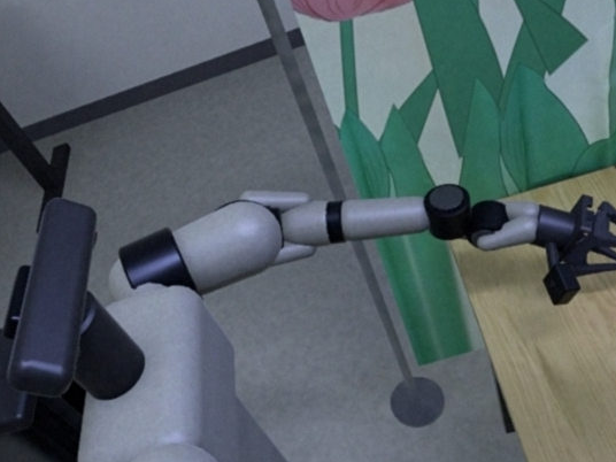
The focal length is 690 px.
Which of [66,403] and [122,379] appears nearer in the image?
[122,379]

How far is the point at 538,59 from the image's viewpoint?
1006 millimetres

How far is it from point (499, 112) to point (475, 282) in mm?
263

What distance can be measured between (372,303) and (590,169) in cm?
95.4

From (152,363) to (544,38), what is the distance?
710mm

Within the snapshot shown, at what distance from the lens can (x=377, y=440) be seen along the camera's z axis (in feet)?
5.782

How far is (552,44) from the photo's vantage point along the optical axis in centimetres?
99.4

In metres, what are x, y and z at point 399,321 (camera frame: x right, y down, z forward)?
(0.260, 0.261, 1.985)

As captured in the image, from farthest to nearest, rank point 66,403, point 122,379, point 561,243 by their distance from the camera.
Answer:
point 561,243 > point 66,403 > point 122,379

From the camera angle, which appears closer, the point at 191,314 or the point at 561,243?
the point at 191,314

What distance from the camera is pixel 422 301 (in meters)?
1.444

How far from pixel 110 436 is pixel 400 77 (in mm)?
658

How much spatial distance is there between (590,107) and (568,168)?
0.128 m

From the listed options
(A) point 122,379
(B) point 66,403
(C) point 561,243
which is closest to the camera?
(A) point 122,379

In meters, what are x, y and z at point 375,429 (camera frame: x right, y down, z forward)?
(0.173, 0.518, 1.785)

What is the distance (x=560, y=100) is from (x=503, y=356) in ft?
1.314

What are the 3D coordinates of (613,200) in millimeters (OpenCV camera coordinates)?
(484, -47, 1126)

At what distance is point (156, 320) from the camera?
2.103ft

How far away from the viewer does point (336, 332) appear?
202.2 centimetres

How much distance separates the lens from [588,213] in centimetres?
95.9

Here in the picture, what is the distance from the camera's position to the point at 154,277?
714 millimetres

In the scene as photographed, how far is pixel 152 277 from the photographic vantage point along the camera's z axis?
714mm
